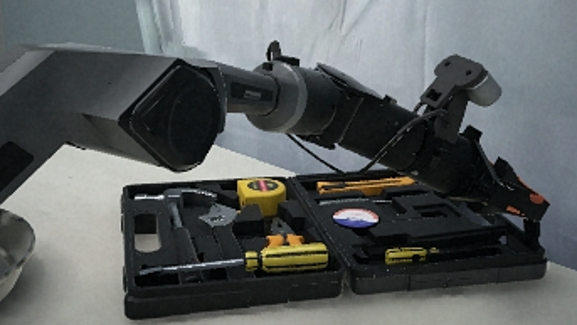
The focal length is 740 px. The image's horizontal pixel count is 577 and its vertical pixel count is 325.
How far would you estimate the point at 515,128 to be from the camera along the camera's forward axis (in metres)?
0.887

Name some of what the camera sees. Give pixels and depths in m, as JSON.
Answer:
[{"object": "utility knife", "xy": [369, 186], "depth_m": 0.922}, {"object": "small screwdriver", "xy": [397, 255], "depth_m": 0.756}, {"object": "adjustable wrench", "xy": [224, 236], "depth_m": 0.786}, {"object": "large screwdriver", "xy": [290, 255], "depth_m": 0.709}]

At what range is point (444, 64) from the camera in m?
0.717

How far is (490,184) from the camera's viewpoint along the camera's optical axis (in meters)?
0.659

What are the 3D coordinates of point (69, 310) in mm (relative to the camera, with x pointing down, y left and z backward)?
(135, 199, -679)

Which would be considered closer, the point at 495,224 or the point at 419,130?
the point at 419,130

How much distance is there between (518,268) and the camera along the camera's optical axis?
2.413 ft

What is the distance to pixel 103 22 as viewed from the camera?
6.113ft

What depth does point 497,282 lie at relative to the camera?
73.8 centimetres

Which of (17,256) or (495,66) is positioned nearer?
(17,256)

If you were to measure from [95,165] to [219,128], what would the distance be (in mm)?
620

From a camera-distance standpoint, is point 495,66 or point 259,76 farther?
point 495,66

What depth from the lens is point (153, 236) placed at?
832 millimetres

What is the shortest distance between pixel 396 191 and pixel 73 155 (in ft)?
1.581

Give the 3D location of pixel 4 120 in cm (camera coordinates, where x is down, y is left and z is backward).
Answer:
(-2.0, 13.6, -35.2)

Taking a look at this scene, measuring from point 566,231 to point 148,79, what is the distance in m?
0.630

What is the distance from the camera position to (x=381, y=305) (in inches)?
27.70

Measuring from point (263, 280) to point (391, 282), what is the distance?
125mm
